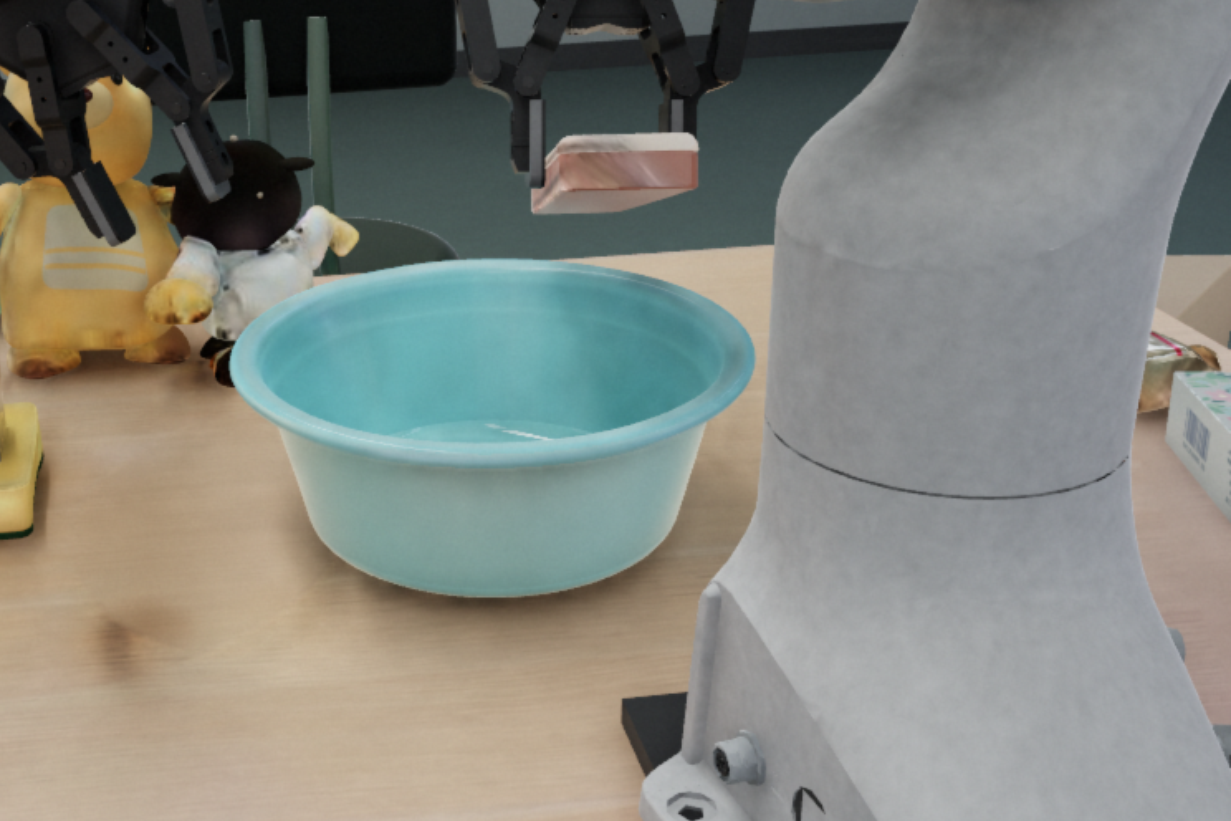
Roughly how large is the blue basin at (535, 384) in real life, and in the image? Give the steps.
Real size ≈ 17.5 cm
Edges: (277, 428), (704, 428)
Apparent size = 704 - 277 = 427 px
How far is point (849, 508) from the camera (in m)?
0.488
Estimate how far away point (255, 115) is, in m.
1.411
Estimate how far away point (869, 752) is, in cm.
47.0
